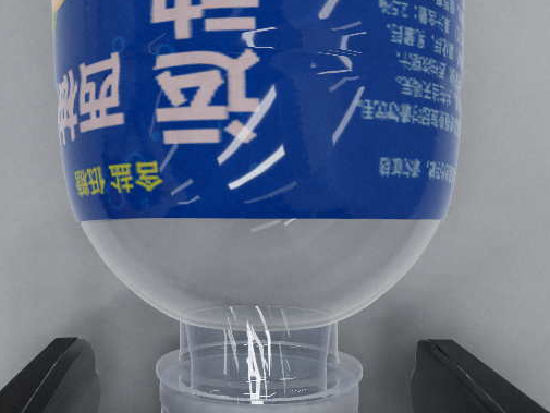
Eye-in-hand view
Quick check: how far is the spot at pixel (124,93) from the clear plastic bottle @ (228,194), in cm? ~1.7 centimeters
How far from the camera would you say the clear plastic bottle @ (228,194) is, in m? ~0.061 meters
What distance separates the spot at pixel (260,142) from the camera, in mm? ~61 millimeters
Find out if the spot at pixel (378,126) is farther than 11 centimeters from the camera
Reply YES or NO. NO
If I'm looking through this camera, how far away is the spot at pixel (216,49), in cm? ~6.0 centimeters
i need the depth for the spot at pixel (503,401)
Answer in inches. ~3.1 inches
